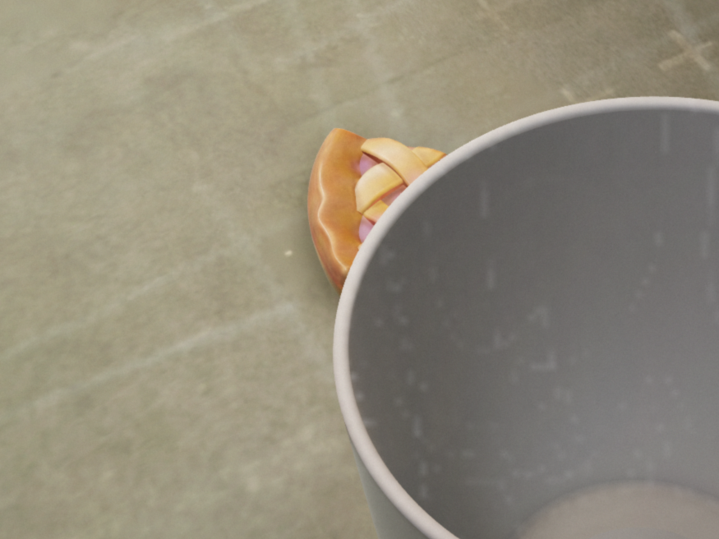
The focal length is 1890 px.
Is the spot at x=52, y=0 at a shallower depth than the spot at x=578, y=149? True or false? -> False.
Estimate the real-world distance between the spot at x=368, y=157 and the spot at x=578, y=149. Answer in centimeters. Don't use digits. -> Thirteen centimetres.
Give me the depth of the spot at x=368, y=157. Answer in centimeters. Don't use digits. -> Fifty-three centimetres.
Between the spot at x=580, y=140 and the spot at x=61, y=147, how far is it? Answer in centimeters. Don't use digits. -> Twenty-one centimetres.
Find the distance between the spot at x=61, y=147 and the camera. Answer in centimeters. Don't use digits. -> Fifty-six centimetres.
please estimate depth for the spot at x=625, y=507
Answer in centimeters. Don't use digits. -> Forty-five centimetres.
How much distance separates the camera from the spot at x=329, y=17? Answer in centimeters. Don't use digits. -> Fifty-nine centimetres.
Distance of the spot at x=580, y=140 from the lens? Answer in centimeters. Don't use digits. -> Forty centimetres.
